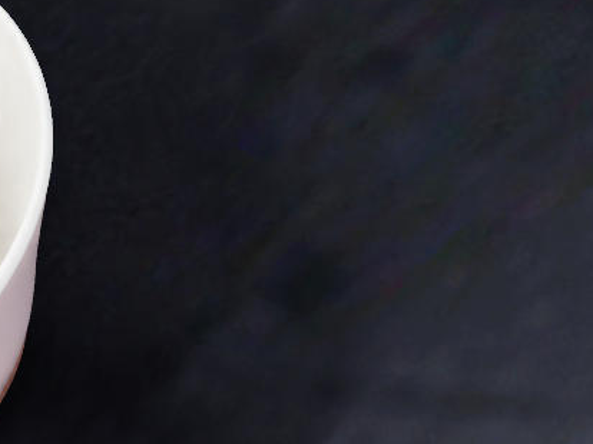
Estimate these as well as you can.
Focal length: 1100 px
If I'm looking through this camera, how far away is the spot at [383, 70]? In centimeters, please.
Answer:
32 centimeters
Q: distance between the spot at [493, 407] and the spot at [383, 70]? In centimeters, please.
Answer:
11 centimeters
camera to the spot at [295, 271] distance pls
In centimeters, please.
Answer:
28 centimeters
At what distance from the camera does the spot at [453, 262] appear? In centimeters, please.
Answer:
29 centimeters
